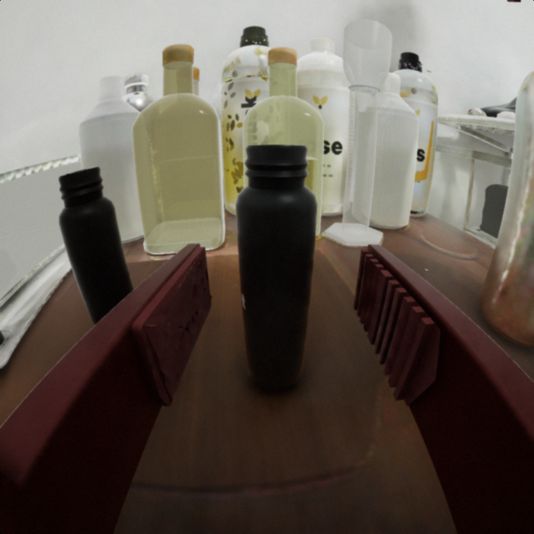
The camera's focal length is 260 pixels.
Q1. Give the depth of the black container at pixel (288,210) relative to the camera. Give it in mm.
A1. 62

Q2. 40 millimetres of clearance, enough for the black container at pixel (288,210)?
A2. Yes

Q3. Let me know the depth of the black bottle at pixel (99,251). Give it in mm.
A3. 78

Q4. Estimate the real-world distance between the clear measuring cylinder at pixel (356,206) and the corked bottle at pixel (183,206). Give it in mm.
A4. 155

